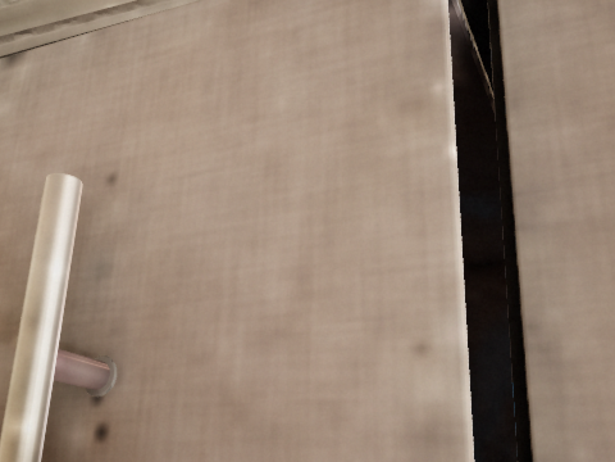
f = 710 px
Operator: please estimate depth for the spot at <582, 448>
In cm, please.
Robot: 16.2 centimetres
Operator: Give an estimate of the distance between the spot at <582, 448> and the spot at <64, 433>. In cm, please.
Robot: 13.2 centimetres
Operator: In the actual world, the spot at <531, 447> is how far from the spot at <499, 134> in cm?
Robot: 8.7 centimetres
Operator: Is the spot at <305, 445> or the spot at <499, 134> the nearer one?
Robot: the spot at <305, 445>
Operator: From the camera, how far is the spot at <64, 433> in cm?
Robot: 19.3 centimetres
